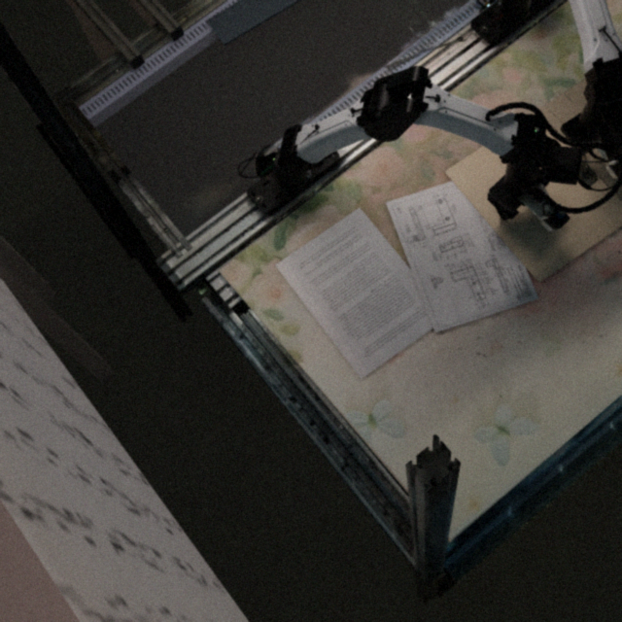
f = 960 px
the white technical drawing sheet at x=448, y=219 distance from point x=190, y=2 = 0.81 m.
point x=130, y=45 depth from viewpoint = 2.13 m.
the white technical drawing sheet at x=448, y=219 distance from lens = 1.92 m.
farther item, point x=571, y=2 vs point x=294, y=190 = Point x=294, y=190.
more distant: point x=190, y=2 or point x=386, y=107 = Point x=190, y=2.
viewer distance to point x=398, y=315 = 1.86 m.
